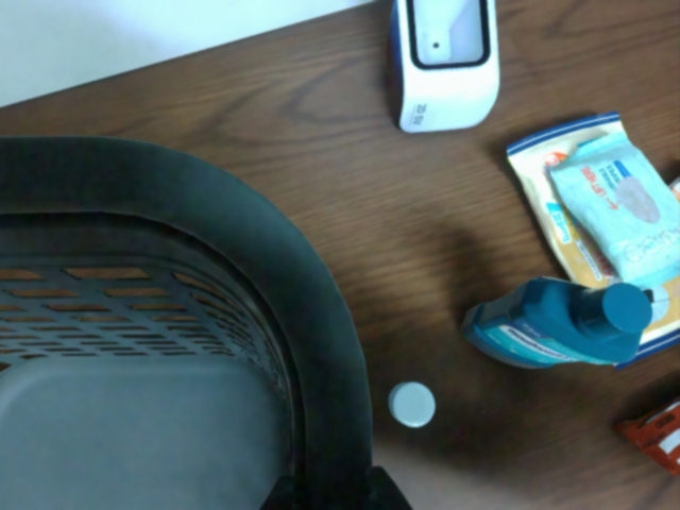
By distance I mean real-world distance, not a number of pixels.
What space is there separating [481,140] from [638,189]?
0.144 meters

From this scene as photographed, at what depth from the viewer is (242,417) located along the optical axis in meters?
0.323

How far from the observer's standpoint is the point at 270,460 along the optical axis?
31.5 cm

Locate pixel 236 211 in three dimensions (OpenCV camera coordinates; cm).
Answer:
(-2.4, -1.0, 9.9)

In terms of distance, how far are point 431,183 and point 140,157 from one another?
1.133 ft

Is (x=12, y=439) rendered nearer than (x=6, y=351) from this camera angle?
Yes

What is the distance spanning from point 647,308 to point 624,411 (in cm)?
20.0

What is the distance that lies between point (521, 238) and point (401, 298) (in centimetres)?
13.0

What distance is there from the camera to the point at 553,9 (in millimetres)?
482

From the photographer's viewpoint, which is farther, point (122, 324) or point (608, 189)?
point (608, 189)

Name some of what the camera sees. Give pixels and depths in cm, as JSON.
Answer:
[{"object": "gray plastic basket", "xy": [58, 190], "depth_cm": 9.9}, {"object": "teal mouthwash bottle", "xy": [598, 333], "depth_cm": 22.6}, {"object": "barcode scanner", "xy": [445, 35], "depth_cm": 41.1}, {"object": "light teal wipes pack", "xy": [641, 210], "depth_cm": 34.3}]

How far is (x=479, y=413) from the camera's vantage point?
0.355 metres

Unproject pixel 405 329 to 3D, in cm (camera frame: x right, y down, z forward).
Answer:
(5.8, 6.6, 37.3)

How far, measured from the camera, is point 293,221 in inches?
15.69

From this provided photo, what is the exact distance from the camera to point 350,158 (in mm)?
419

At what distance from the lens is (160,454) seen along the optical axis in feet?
1.029

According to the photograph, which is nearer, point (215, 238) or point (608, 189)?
point (215, 238)

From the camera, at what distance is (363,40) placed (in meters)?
0.461
